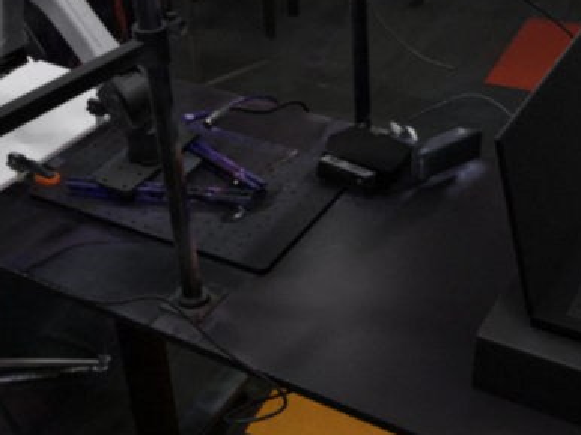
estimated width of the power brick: 0.13 meters
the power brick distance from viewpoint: 1.50 meters
